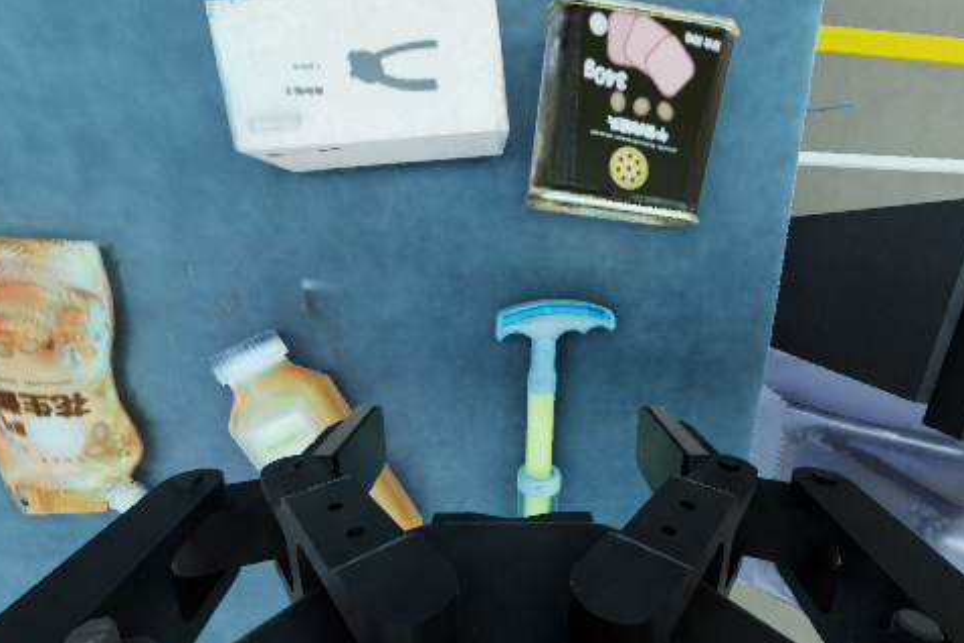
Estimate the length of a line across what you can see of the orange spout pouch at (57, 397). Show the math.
Real span ≈ 18.3 cm
Opposite edges: (7, 239), (93, 511)
Span in pixels = √((93 − 7)² + (511 − 239)²) = 285 px
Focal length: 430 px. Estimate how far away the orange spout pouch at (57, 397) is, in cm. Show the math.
Distance from the camera = focal length × real span / span in pixels = 430 × 18.3 / 285 = 27.6 cm
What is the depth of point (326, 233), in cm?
26.6
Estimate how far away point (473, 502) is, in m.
0.32
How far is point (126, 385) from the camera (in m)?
0.29
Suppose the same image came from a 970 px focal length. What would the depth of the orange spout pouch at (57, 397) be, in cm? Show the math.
Distance from the camera = focal length × real span / span in pixels = 970 × 18.3 / 285 = 62.3 cm
